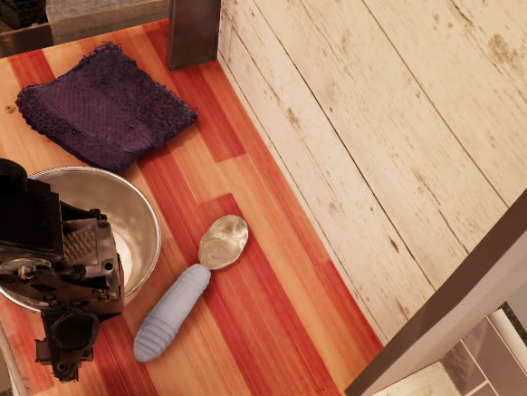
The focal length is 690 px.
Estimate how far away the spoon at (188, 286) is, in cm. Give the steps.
Real size: about 13.5 cm
Edges: (134, 355), (242, 219)
Apparent size = sqrt((242 - 134)^2 + (355 - 219)^2) = 174 px
Distance = focal length * real size / apparent size = 690 * 13.5 / 174 = 53.5 cm
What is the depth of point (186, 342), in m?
0.508
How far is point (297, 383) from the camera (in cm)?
51.1
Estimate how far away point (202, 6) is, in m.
0.564
